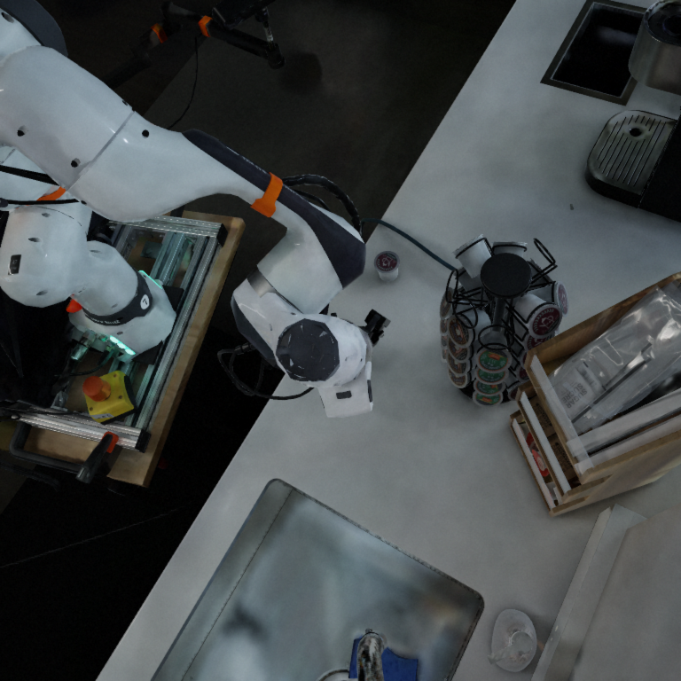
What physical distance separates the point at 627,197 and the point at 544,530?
0.655m

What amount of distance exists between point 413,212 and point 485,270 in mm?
495

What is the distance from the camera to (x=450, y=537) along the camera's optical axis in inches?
39.63

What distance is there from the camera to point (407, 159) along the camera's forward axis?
7.937 ft

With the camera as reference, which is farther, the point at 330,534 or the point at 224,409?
the point at 224,409

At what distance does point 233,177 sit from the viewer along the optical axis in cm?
65.4

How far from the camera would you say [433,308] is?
1.180m

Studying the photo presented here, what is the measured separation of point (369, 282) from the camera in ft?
4.019

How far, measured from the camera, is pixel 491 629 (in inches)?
37.16

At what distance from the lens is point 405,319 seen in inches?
46.43

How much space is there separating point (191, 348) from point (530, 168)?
0.791m

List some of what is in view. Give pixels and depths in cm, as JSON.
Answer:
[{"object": "clear plastic pack", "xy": [612, 370], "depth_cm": 72.8}]

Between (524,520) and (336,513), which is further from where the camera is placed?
(336,513)

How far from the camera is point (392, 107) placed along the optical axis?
99.96 inches

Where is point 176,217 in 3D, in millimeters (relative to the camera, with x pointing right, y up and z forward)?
(-360, 269, 1348)

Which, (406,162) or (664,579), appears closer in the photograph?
(664,579)

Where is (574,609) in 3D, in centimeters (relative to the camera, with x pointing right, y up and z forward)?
(32.2, -37.1, 84.8)

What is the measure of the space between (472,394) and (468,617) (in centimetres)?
40.1
